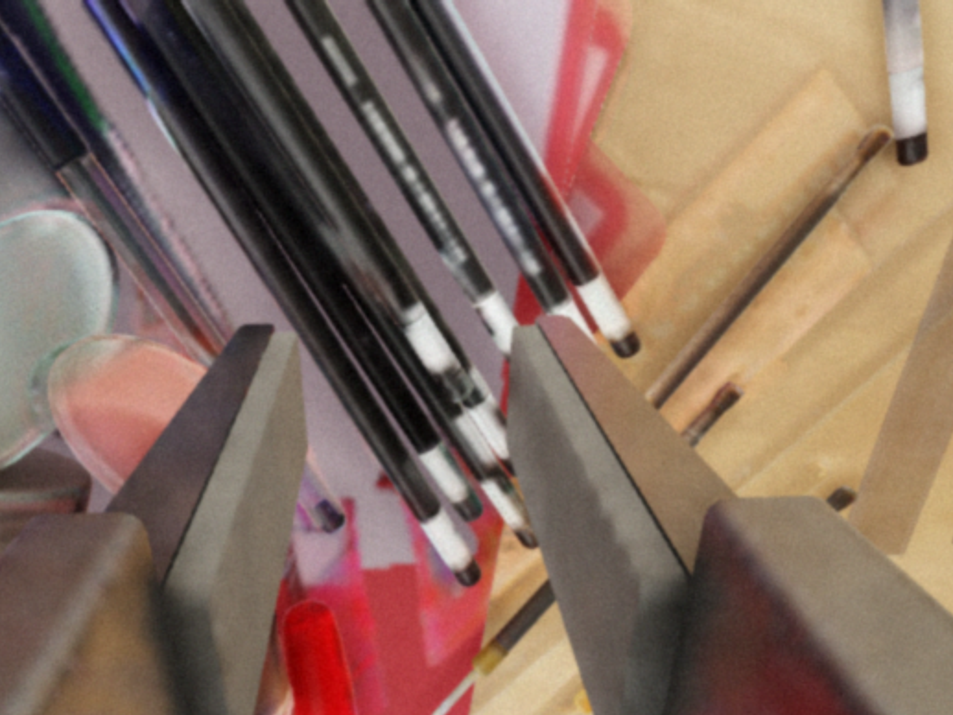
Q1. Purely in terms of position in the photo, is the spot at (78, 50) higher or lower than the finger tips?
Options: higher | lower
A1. higher

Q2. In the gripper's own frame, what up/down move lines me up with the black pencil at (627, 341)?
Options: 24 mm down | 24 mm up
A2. 24 mm down

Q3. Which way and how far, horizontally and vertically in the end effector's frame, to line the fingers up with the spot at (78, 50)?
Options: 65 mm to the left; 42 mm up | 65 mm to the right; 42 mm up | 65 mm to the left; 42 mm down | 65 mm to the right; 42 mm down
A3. 65 mm to the left; 42 mm up

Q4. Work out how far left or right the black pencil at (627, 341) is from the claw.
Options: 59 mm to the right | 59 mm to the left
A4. 59 mm to the right

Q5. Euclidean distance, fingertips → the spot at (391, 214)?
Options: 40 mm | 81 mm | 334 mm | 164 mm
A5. 81 mm

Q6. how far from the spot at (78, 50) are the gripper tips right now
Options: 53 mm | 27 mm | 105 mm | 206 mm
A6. 105 mm

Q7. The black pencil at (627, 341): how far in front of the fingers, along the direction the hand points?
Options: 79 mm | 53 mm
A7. 79 mm

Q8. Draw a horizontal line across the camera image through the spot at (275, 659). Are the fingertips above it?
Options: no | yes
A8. yes

